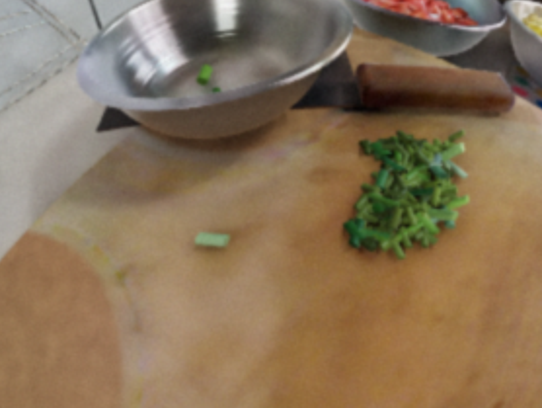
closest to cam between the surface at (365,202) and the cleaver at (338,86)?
the surface at (365,202)

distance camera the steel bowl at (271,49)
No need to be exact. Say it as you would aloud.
twenty-six centimetres

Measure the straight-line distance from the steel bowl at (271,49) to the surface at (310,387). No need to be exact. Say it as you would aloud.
twenty-three centimetres

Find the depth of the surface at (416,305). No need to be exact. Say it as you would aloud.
fifteen centimetres

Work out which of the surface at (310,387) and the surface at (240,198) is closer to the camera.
the surface at (310,387)

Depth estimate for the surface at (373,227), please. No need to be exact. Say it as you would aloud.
seventeen centimetres

